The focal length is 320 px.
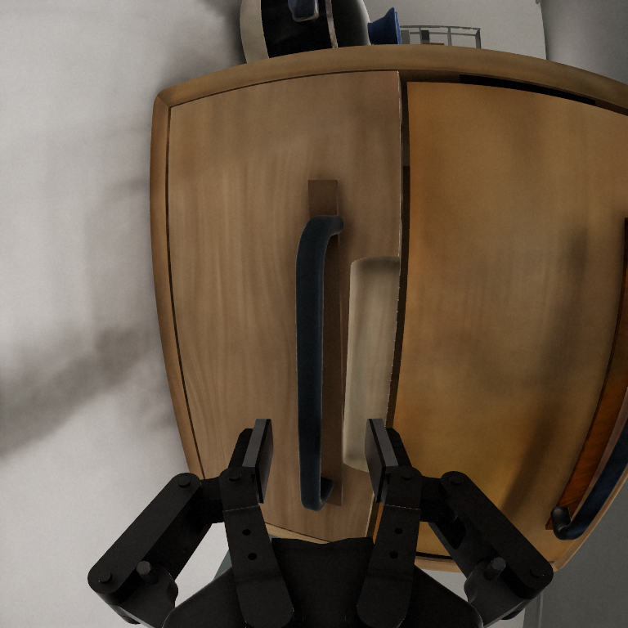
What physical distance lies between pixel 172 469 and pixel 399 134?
0.271 metres

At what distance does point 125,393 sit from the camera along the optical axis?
17.6cm

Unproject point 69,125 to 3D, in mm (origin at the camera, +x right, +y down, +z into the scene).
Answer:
(-126, -97, 111)

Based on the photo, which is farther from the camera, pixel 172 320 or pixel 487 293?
pixel 172 320

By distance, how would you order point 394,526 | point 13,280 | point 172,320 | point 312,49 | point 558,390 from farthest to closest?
point 312,49
point 172,320
point 558,390
point 13,280
point 394,526

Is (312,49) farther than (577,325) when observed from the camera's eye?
Yes

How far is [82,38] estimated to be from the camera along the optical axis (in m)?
0.096

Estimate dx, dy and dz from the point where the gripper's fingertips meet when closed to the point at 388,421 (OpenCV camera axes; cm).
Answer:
(8.8, 7.0, 22.2)

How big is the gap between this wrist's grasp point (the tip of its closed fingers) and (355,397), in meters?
0.039

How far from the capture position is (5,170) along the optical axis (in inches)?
3.38

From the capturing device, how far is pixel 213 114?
151 millimetres

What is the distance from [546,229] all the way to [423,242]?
0.198 ft

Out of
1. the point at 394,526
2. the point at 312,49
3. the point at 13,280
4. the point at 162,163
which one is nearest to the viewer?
the point at 394,526

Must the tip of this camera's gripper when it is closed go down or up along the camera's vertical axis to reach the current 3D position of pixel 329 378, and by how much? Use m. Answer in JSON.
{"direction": "up", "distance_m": 0.027}

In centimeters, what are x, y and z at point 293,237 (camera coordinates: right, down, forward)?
(-1.0, -3.8, 15.6)

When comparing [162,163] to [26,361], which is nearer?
[26,361]

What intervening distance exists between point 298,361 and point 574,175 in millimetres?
153

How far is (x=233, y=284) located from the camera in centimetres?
17.4

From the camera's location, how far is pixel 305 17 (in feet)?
0.606

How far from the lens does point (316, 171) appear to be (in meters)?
0.143

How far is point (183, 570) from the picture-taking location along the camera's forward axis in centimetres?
22.0

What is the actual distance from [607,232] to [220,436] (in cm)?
26.4

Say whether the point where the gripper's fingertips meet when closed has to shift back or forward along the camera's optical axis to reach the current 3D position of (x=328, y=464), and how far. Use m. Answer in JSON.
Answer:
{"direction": "forward", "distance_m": 0.035}

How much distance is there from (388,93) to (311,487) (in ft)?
0.647

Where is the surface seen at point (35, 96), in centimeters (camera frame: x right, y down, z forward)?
(-13.4, -10.5, 8.7)

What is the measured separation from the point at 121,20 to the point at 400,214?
0.685ft

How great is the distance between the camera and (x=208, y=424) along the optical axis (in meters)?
0.212
